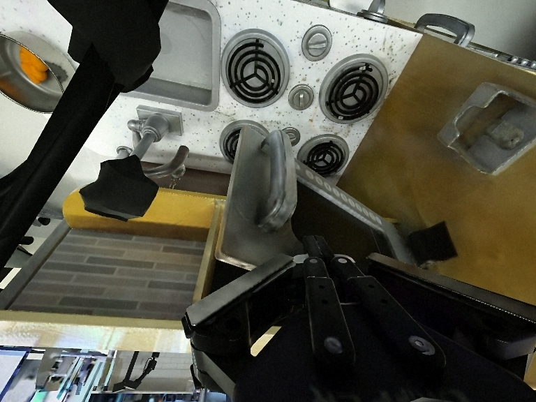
Relative move from jaws to the surface at 326,148? 9.9cm right; 7.9cm up; 38.5cm forward
How far must the end effector travel sideways and vertically to aim directly at the hob knob near 318,47? 4.6cm right; 24.8cm up
How much do the fingers need to go left or right to get in line with the tap spout near 165,169? 21.6cm left
Quick check: fingertips to the hob knob near 318,47, along the approach axis, how far? 26.7cm
L/R offset to the surface at 390,209 from the tips? 18.6cm right
Horizontal and vertical move so the jaws point at the surface at 216,105? 15.6cm left; 16.9cm up
